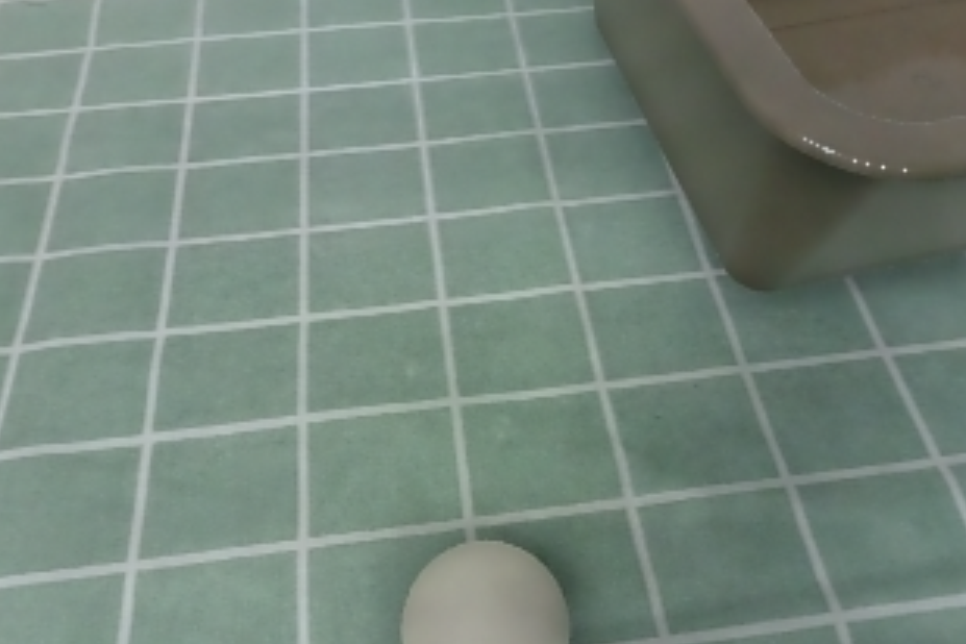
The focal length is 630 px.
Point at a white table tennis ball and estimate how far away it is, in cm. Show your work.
Location: (473, 611)
Edges: (400, 629), (568, 629)
Size in the image = 568 − 400 = 168 px
Real size ≈ 3.8 cm
Depth = focal length × real size ÷ size in the image = 630 × 3.8 ÷ 168 = 14.2 cm
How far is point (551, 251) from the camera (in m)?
0.230
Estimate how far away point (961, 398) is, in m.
0.203
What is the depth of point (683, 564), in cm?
17.8
